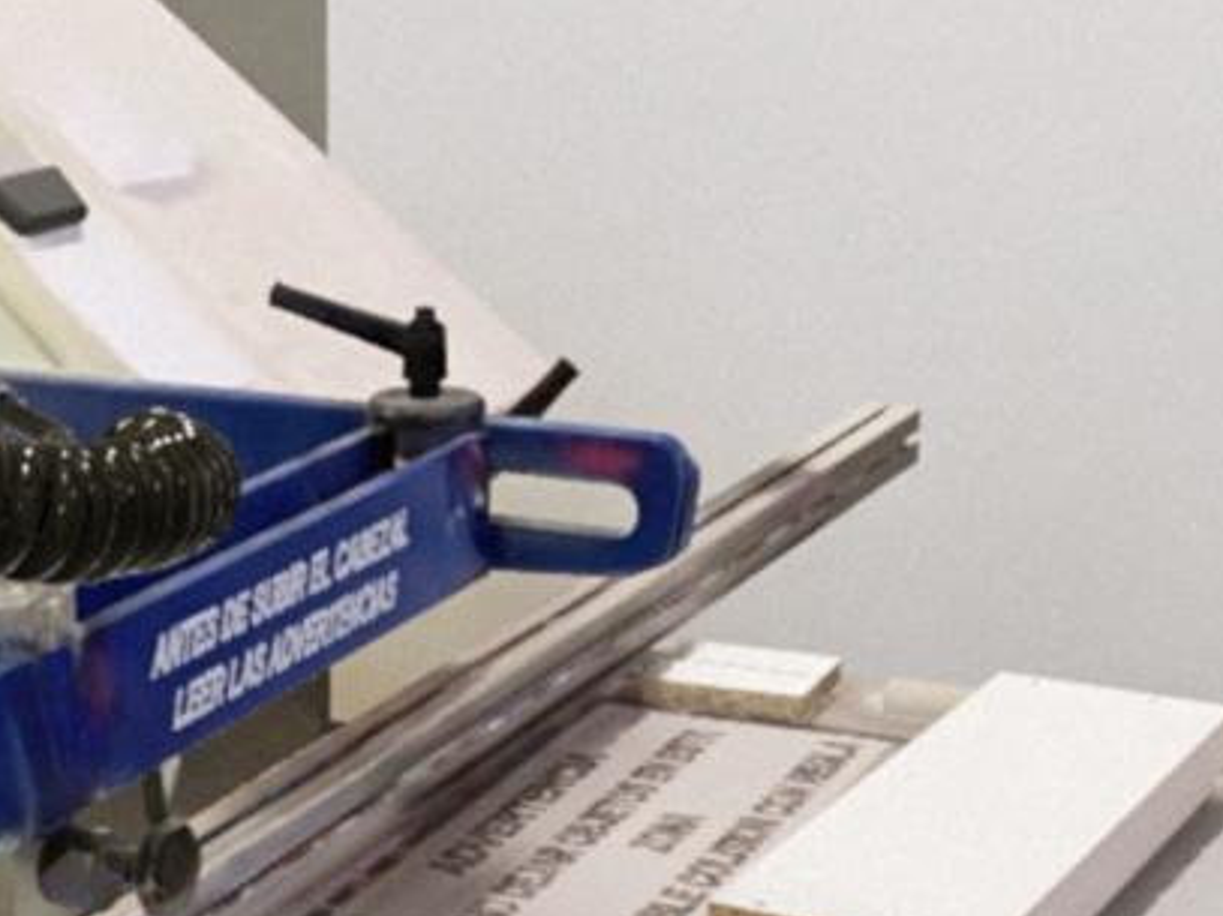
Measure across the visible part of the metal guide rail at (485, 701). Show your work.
True size ~ 5.6 cm
Edge pixels: (455, 657), (513, 742)
Apparent size = sqrt((513 - 455)**2 + (742 - 657)**2) = 103 px
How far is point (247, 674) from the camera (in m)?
1.179
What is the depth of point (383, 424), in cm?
134.1
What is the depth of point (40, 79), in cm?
162.3
